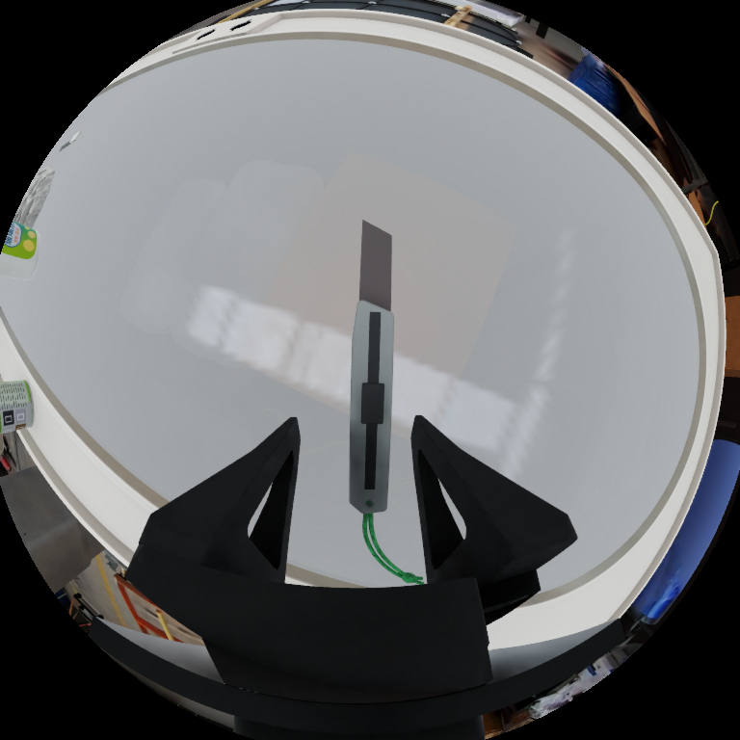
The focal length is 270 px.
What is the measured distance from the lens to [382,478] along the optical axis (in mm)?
143

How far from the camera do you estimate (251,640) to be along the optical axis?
0.025m

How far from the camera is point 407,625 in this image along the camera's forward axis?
1.13 inches

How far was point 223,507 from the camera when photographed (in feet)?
0.159

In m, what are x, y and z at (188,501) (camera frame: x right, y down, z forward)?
(-0.043, 0.031, 0.047)

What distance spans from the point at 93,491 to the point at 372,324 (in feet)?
1.046

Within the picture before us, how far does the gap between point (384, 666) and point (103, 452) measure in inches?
10.70

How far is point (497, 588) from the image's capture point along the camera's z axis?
45 millimetres

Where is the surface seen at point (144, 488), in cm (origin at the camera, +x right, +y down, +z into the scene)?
(-18.2, 9.6, 14.6)

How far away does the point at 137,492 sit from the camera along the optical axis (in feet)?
0.449

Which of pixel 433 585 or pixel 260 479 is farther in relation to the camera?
pixel 260 479

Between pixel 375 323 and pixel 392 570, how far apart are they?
17.1 cm

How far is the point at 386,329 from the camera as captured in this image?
14.1 centimetres

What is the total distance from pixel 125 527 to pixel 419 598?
0.293 metres

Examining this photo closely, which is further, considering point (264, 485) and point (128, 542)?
point (128, 542)

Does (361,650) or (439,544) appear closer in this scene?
(361,650)

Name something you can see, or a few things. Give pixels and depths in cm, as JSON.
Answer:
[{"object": "green cord", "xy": [367, 517], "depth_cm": 15.0}]

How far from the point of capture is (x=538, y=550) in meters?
0.035
